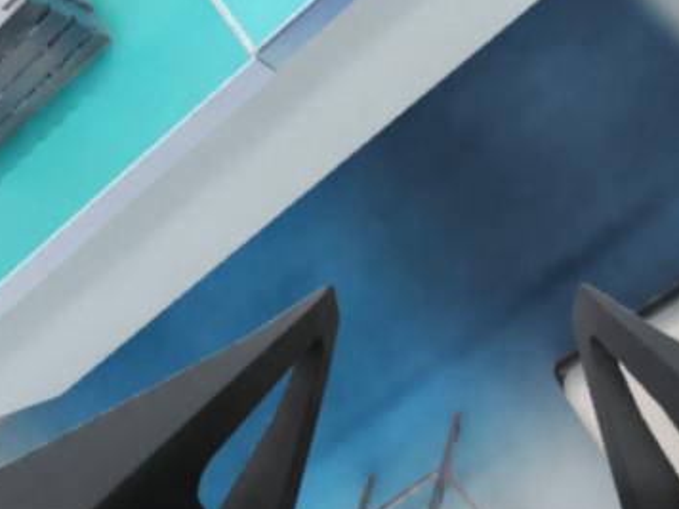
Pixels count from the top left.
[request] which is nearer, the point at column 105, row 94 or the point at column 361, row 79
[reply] The point at column 105, row 94
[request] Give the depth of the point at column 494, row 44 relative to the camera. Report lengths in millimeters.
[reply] 841 mm
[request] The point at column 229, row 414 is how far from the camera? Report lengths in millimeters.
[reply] 77 mm
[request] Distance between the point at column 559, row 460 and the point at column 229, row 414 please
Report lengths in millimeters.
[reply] 1037 mm
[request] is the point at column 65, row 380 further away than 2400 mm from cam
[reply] No
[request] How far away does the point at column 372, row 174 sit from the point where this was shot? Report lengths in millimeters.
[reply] 1020 mm
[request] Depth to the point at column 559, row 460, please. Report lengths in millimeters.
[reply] 840 mm
